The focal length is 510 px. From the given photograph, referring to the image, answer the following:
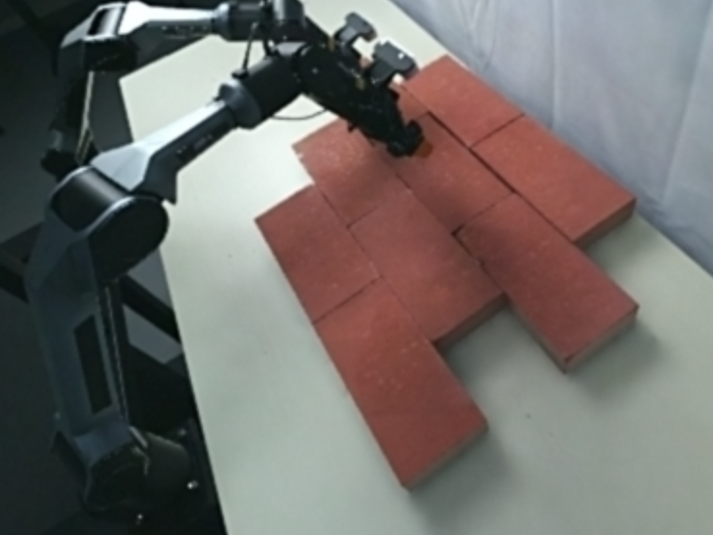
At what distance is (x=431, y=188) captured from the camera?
0.79 meters

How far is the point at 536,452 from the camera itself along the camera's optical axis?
0.62 metres

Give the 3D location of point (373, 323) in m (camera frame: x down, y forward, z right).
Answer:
(0.063, 0.710, 0.029)

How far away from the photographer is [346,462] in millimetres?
687

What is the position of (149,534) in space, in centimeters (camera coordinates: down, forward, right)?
(30.6, 69.9, -24.4)

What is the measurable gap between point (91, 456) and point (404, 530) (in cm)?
34.4

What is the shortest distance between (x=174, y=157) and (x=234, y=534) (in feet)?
1.54

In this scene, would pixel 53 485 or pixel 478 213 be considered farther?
pixel 53 485

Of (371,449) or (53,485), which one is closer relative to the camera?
(371,449)

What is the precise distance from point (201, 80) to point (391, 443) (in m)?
0.98

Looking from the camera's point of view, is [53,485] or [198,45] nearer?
[53,485]

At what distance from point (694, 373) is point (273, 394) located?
21.48 inches

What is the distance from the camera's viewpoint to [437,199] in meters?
0.78

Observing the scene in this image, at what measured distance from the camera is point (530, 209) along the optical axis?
0.72 m

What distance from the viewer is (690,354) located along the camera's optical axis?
2.033ft

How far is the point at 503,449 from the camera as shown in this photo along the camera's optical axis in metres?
0.64

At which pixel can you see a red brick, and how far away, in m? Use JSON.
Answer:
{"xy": [570, 306], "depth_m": 0.640}

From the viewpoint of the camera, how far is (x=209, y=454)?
2.449 feet
